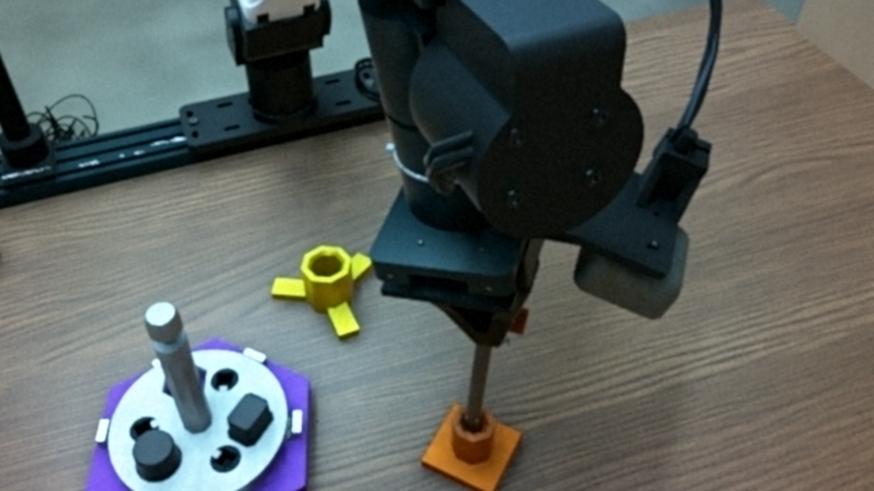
Do you know how wide the black cylinder seen at (158, 448) is?
Roughly 2.6 cm.
Need depth of the stand seen at (460, 457) from the camera.
Roughly 52.1 cm.
